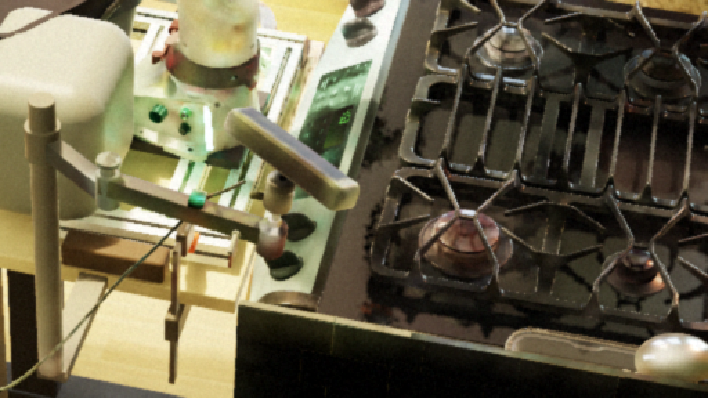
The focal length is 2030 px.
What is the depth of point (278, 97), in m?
3.01
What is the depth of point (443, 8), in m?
3.05
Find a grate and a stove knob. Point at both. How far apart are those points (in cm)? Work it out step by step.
Grate: at (571, 14), depth ≈ 301.1 cm
Stove knob: at (278, 272), depth ≈ 265.1 cm
Gap across the image ≈ 56.0 cm
Depth gap = 301.1 − 265.1 = 36.0 cm
Straight-line distance = √(gap across the image² + depth gap²) = √(56.0² + 36.0²) = 66.6 cm
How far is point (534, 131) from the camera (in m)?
2.88
